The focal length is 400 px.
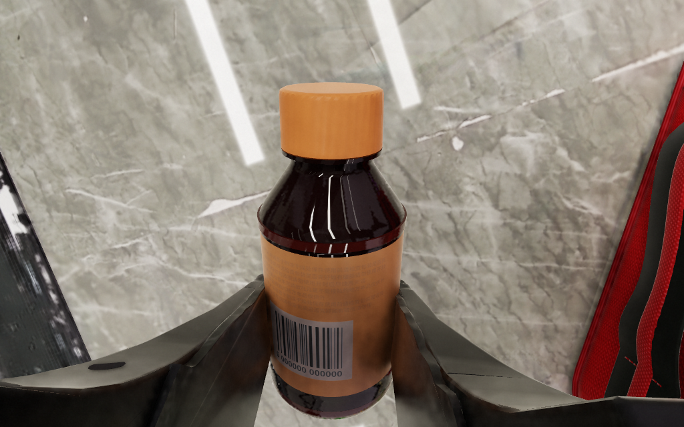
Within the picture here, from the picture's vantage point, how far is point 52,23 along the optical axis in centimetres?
22.6

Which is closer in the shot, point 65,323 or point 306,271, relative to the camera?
point 306,271

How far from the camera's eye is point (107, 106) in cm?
23.1

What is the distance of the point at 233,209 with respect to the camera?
0.23 m

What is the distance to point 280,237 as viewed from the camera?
10.3 centimetres

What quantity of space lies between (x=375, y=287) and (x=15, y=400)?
0.269ft

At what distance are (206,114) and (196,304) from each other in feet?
0.38

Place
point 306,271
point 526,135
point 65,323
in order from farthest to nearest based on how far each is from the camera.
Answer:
point 65,323 > point 526,135 > point 306,271

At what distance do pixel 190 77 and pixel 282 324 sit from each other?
16.9 centimetres

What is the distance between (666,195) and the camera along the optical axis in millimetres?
180

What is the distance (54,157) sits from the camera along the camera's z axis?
0.24m

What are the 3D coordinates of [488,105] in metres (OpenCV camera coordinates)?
(0.080, -0.059, 0.218)

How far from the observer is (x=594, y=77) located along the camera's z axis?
0.696 ft

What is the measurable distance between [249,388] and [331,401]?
1.05 inches

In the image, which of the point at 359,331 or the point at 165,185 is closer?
the point at 359,331

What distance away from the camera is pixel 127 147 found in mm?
234

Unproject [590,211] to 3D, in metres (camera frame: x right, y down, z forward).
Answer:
(0.138, -0.001, 0.222)

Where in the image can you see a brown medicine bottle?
(348, 273)
